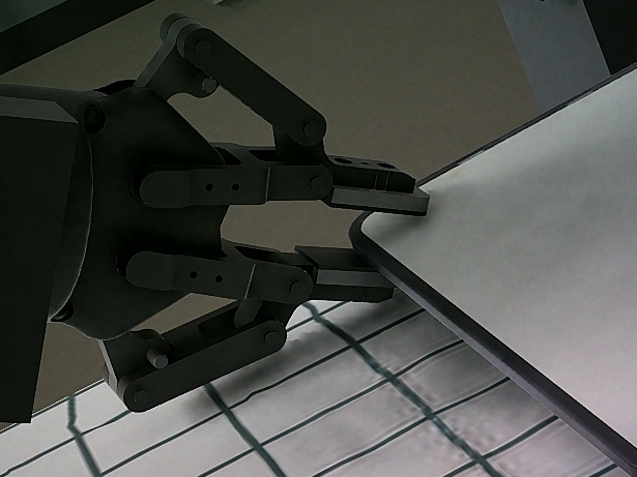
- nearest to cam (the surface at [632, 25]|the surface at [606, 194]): surface at [606, 194]
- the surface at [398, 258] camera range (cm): 72.4
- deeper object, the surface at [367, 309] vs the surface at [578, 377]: surface at [367, 309]
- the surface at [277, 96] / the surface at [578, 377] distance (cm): 14.8
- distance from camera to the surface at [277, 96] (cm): 70.7
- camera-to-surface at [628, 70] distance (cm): 78.2
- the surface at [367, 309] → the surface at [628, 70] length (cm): 12.8
